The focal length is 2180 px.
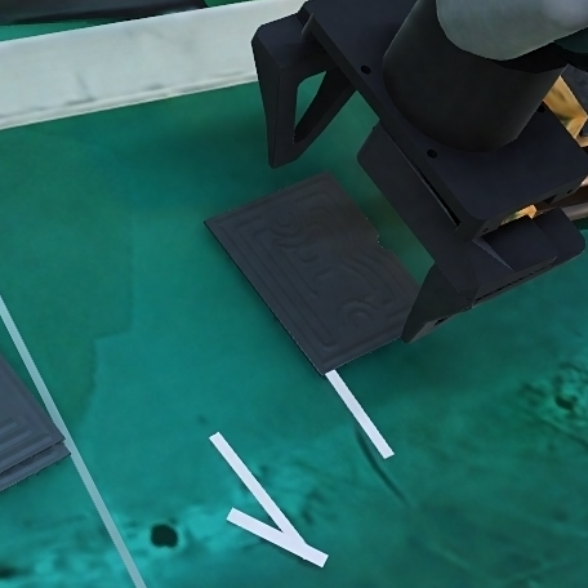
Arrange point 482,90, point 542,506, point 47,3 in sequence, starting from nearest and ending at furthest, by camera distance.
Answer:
point 482,90 → point 542,506 → point 47,3

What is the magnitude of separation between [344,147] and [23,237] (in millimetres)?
159

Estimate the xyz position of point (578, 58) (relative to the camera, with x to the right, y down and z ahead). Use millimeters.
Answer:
(92, -76, 706)

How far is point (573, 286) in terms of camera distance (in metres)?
0.928

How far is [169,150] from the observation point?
88.7 cm

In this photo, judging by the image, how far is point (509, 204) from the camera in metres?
0.768

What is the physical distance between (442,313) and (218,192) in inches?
5.23

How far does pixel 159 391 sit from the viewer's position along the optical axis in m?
0.818

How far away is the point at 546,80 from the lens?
0.752m

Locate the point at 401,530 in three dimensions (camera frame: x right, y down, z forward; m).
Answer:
(0.041, 0.089, 0.822)

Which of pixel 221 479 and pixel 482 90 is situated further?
pixel 221 479

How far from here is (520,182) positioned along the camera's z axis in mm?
776

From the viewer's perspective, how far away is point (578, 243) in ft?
2.664

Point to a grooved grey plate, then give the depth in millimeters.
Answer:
(324, 274), 876 millimeters

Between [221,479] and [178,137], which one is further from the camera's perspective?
[178,137]

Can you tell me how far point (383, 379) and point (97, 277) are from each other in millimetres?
120

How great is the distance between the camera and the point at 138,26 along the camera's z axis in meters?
0.919

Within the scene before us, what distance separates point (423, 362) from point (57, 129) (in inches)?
6.83
